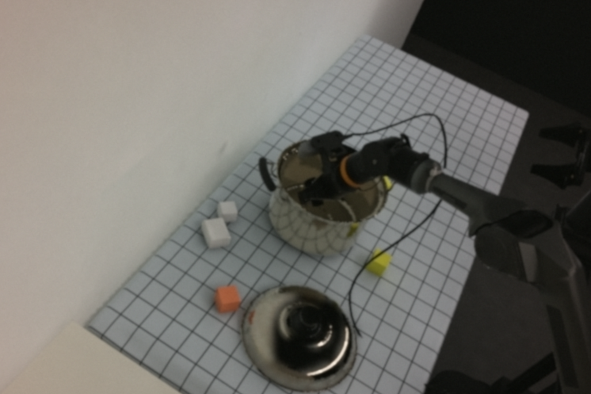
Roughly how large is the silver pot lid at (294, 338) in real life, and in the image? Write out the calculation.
Physical size ≈ 19.8 cm
Opposite edges: (241, 338), (356, 338)
Apparent size = 356 - 241 = 115 px
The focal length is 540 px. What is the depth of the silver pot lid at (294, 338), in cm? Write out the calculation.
Distance = focal length * physical size / apparent size = 540 * 19.8 / 115 = 93.0 cm
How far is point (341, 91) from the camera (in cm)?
143.1
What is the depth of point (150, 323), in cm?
91.0
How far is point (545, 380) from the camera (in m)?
1.912
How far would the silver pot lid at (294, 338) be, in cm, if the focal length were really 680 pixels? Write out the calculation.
Distance = focal length * physical size / apparent size = 680 * 19.8 / 115 = 117.1 cm
